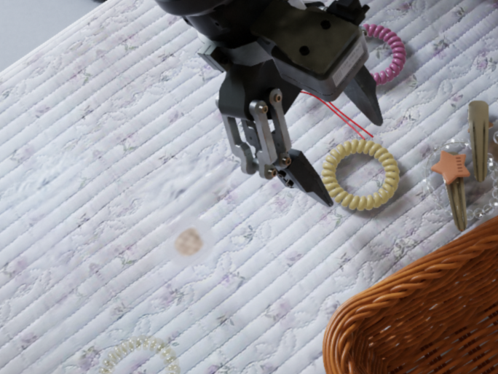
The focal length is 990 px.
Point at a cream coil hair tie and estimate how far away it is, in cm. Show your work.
Position in the image: (372, 147)
Opposite edges: (344, 141), (377, 207)
Apparent span = sqrt((377 - 344)**2 + (207 - 141)**2) = 74 px
Physical span ~ 5.4 cm
Distance = focal length * physical span / apparent span = 990 * 5.4 / 74 = 72.2 cm
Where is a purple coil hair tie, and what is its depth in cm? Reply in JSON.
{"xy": [396, 49], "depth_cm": 73.5}
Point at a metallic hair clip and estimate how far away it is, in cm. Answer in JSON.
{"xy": [475, 114], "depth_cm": 69.9}
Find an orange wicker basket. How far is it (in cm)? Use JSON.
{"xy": [380, 309], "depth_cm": 59.6}
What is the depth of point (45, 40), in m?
1.11
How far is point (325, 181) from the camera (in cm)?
68.7
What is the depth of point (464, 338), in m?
0.63
